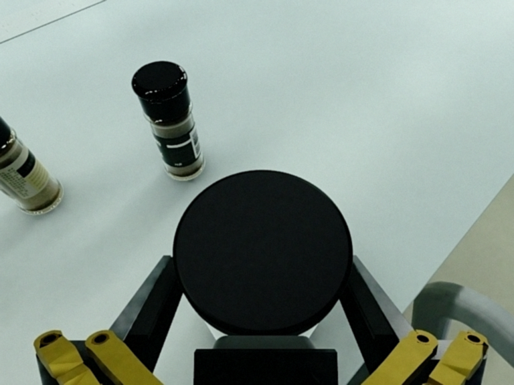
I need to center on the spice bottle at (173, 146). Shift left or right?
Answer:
left
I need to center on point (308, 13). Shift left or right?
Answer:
right
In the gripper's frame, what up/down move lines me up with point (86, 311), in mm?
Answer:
60 down
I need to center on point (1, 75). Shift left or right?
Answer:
left
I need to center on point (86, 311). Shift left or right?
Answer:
left
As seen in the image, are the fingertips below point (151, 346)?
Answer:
no
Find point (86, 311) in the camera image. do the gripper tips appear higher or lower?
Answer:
higher
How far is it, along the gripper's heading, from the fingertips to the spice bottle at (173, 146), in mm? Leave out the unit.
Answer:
86
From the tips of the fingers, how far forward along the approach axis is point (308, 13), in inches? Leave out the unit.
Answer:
13.5
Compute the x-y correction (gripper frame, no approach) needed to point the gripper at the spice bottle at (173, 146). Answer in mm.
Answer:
72 to the left, 60 up
